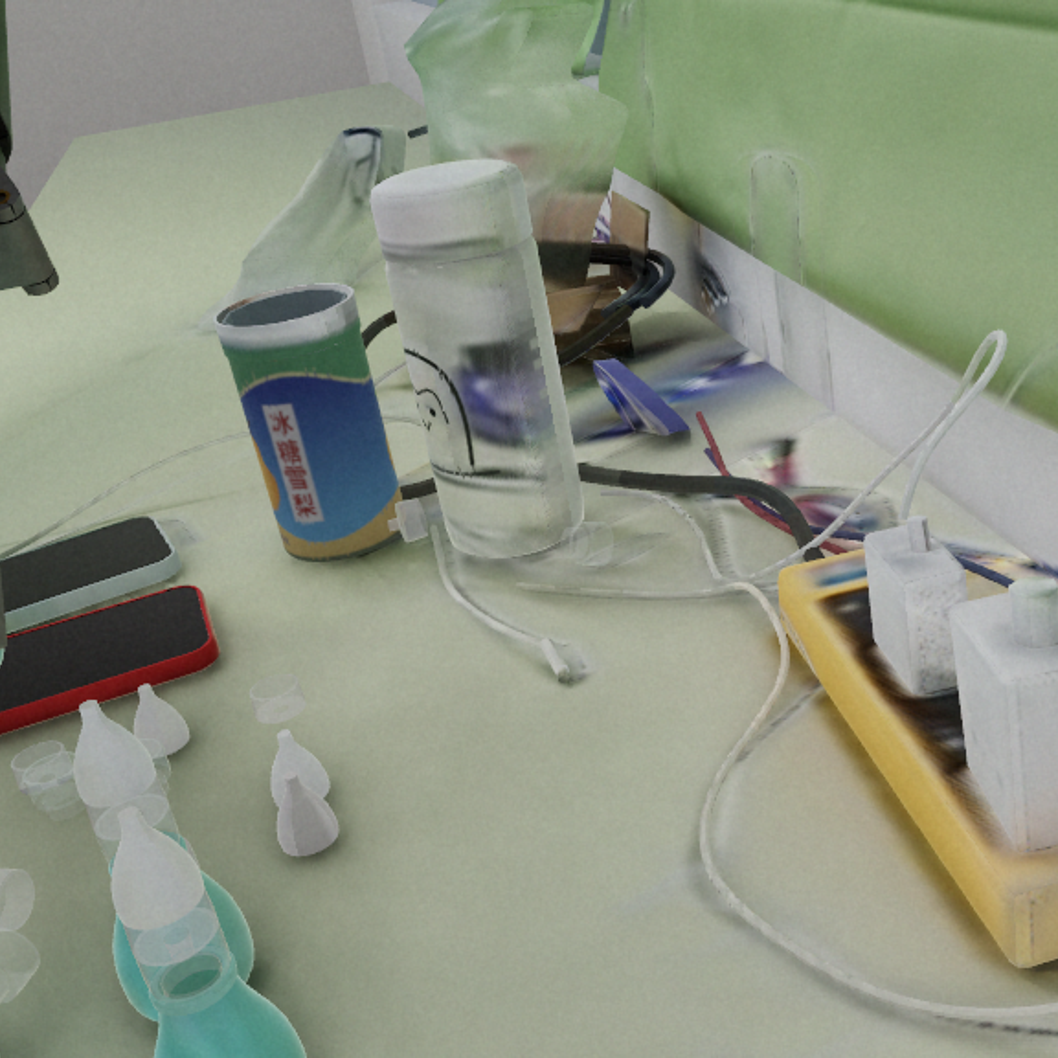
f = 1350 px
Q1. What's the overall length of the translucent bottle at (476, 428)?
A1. ~139 millimetres

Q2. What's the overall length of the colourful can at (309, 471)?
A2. ~98 millimetres

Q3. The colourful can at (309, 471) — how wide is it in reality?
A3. ~61 millimetres

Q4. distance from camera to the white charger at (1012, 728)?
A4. ~345 millimetres

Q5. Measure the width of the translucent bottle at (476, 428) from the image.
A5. ~67 millimetres

